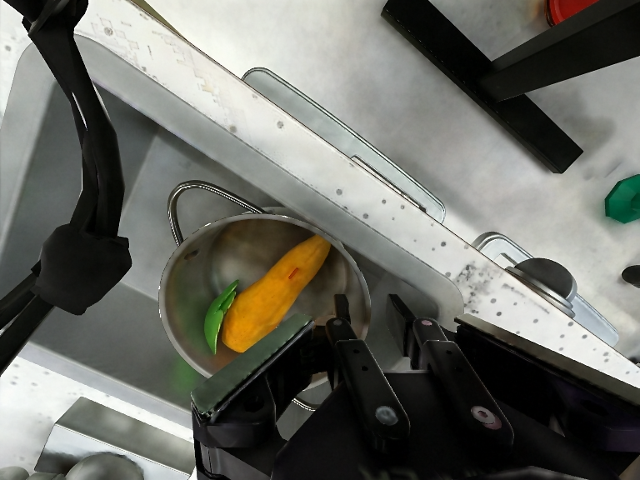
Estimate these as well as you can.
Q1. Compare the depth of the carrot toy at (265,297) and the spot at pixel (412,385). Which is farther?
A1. Depth comparison of the carrot toy at (265,297) and the spot at pixel (412,385): the farther is the carrot toy at (265,297).

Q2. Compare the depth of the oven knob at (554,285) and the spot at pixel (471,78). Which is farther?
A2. Depth comparison of the oven knob at (554,285) and the spot at pixel (471,78): the farther is the spot at pixel (471,78).

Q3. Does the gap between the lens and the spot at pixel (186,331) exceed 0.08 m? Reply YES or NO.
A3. YES

